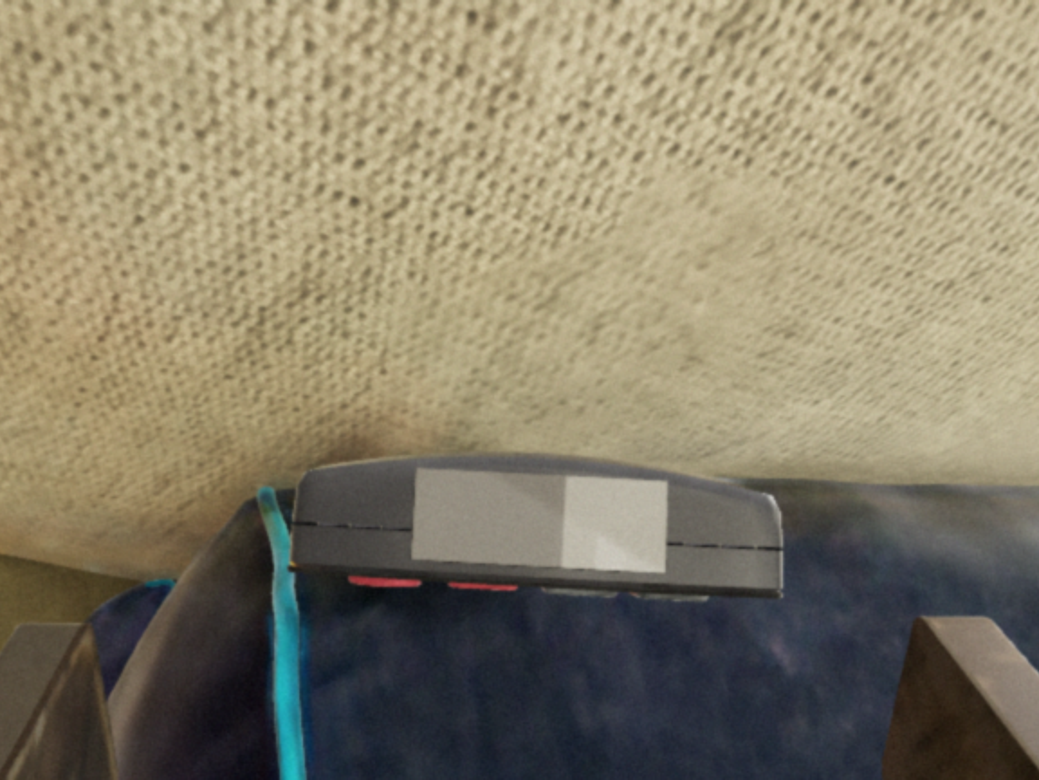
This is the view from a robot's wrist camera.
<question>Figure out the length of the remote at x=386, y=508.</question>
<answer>Looks like 4.7 cm.</answer>
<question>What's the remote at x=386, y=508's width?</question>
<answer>I'd estimate 1.3 cm.</answer>
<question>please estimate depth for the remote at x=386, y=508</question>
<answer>Estimated at 8.9 cm.</answer>
